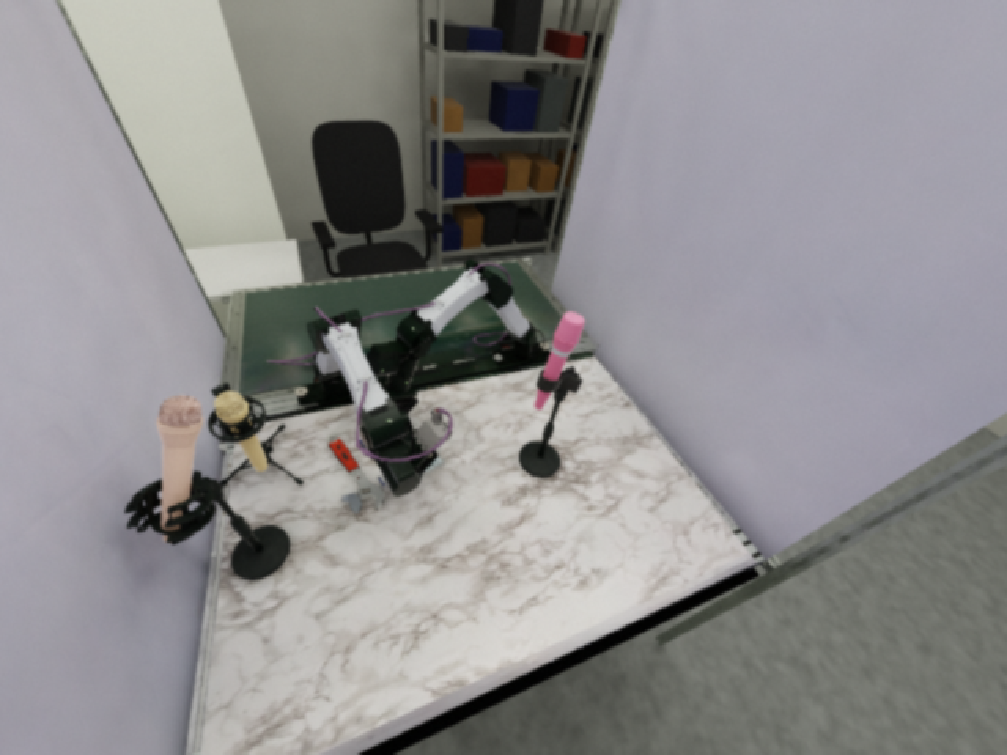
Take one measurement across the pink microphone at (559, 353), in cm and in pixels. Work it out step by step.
True span ≈ 14.6 cm
Edge pixels: (548, 379), (577, 313)
Span in the image = sqrt((577 - 548)^2 + (379 - 313)^2) = 72 px
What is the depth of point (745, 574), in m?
0.975
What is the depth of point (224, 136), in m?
1.661
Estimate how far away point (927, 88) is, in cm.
55.3
